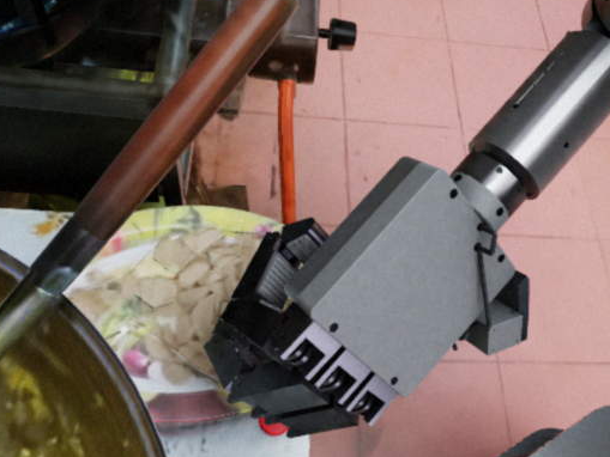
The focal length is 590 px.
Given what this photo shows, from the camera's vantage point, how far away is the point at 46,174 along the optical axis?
0.610 m

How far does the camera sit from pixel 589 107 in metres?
0.316

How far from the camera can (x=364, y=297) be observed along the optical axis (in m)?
0.300

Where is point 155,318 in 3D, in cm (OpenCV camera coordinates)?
(-14.1, 8.6, 56.0)

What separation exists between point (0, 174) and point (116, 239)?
14.2 centimetres

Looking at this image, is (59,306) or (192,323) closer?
(59,306)

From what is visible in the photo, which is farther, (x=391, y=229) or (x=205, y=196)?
(x=205, y=196)

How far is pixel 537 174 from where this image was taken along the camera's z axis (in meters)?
0.314

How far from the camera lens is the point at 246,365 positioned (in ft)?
1.170

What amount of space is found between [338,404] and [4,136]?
42.0 centimetres

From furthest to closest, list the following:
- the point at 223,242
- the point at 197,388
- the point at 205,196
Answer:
the point at 205,196 → the point at 223,242 → the point at 197,388

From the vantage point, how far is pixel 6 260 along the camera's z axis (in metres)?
0.340

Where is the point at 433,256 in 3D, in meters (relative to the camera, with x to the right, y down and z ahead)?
(0.069, 0.015, 0.311)

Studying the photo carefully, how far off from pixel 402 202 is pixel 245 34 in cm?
12.0

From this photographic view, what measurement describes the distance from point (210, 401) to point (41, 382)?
180mm

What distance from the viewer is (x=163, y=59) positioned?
1.744 feet

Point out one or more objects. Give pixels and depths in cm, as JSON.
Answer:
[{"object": "meat slice", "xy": [164, 254], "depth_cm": 58.7}, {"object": "orange gas hose", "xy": [283, 104], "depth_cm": 66.3}, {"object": "burner knob", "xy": [346, 32], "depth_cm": 68.6}, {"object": "ladle", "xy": [133, 168], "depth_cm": 31.1}]

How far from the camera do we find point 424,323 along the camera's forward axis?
0.324 meters
